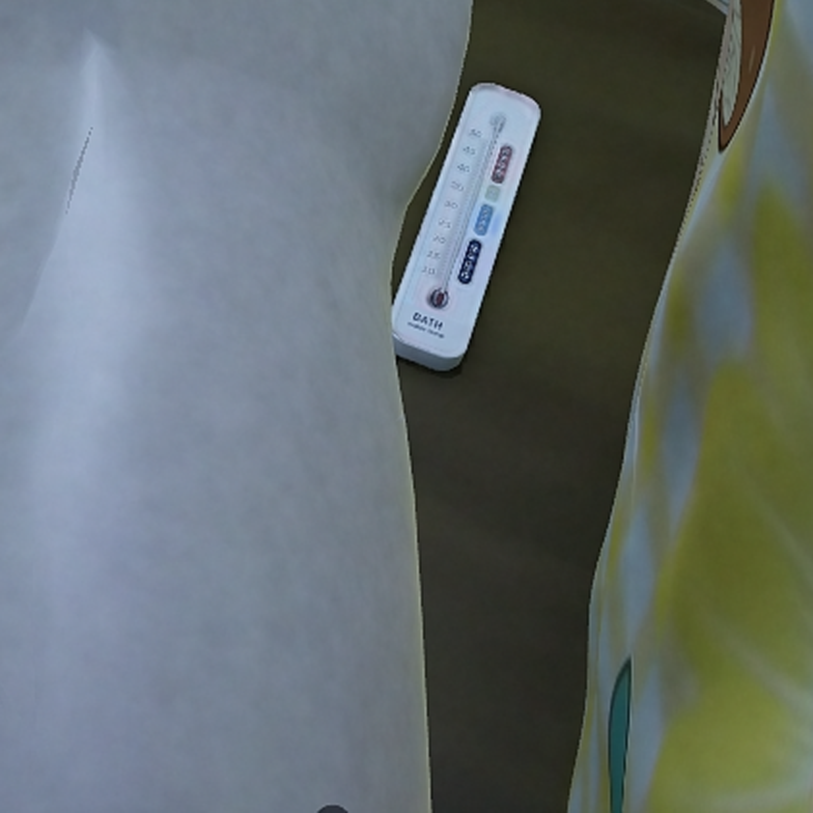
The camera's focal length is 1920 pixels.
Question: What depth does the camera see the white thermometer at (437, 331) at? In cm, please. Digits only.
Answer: 68.6

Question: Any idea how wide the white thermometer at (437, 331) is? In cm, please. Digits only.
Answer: 2.9

